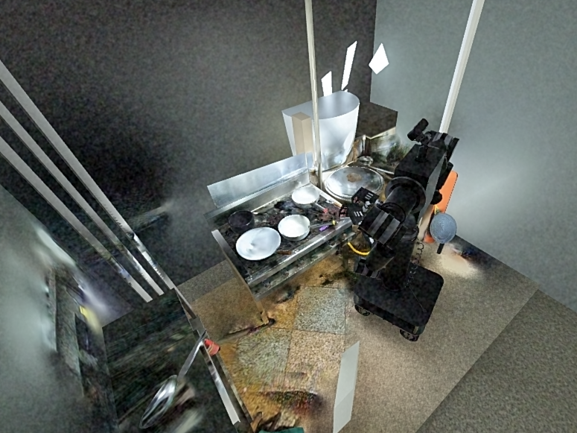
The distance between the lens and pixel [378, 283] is 2.11 m.
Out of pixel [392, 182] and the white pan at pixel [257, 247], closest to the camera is pixel [392, 182].
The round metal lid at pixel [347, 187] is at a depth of 2.47 m.
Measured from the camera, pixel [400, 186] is 1.31 m away.
